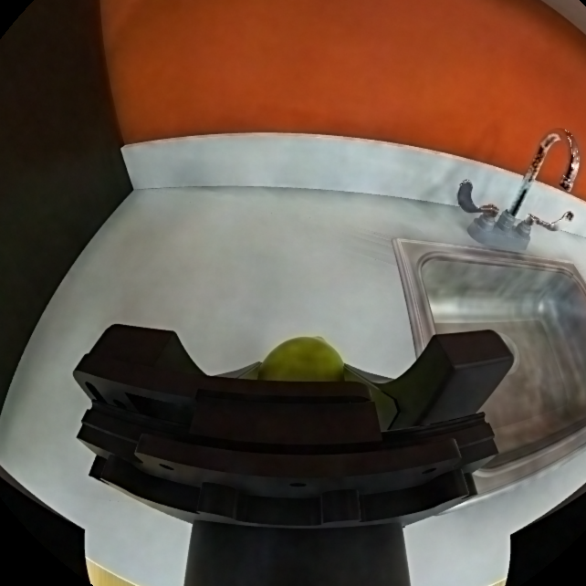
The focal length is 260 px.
Operator: Compute the left/right, up/down and forward/back components of the move to the faucet handle at pixel 464,203, in the hand frame. Answer in a sentence.
Robot: Reaching the faucet handle at pixel 464,203 means the fingers travel 9.8 in right, 1.9 in up and 9.5 in forward.
